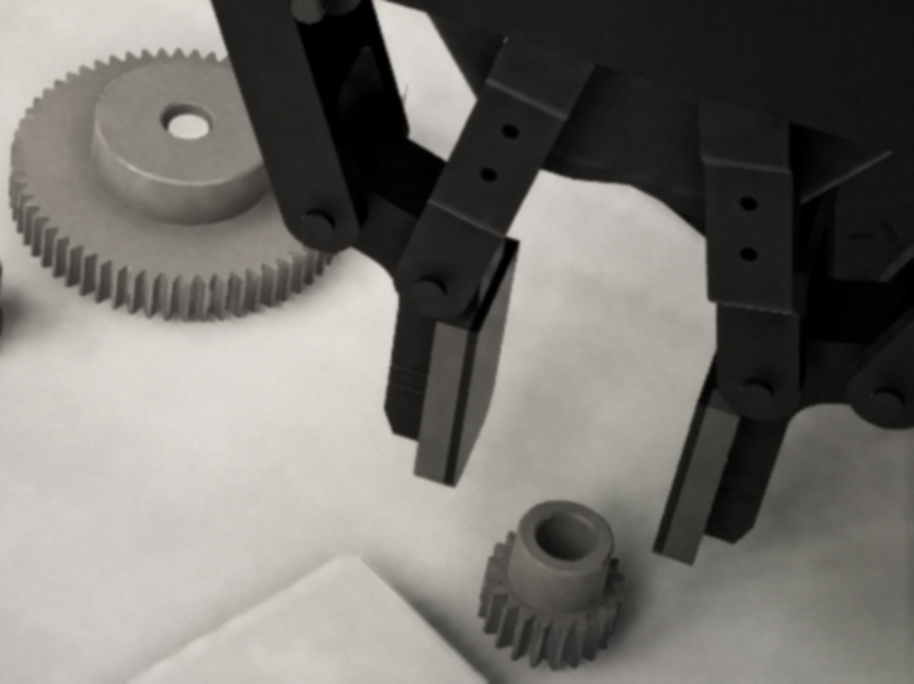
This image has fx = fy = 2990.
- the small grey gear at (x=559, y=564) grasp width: 23 mm.
